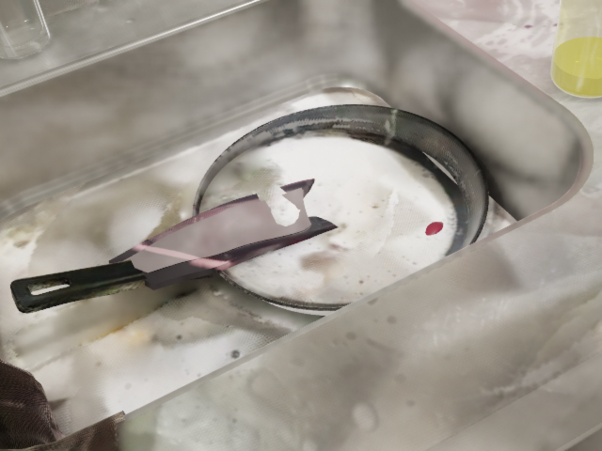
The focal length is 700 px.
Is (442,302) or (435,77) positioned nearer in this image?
(442,302)

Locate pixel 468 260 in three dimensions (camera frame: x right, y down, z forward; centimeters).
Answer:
(11.4, 2.4, 47.7)

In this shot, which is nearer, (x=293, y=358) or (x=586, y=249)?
(x=293, y=358)

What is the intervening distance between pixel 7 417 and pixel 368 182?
1.330 ft

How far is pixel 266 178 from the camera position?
73.9 cm

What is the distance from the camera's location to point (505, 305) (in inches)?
17.63

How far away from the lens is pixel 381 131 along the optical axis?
78.8cm

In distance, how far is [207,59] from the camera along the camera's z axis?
78.6 centimetres

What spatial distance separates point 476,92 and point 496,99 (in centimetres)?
2.9

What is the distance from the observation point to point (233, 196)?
2.360ft

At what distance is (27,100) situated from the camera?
720mm

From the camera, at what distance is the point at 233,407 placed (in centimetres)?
42.0

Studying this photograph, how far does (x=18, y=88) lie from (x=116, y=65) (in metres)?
0.101

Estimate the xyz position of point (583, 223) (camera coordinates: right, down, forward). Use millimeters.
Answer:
(197, -2, 488)

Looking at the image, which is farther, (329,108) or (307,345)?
(329,108)

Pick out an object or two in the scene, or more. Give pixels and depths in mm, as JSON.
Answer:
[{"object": "black frying pan", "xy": [388, 201], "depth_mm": 707}, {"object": "kitchen utensil", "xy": [235, 237], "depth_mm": 670}, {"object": "steel sink", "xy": [90, 131], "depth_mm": 772}]

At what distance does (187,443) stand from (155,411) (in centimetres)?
3.2

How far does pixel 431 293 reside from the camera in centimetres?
46.2
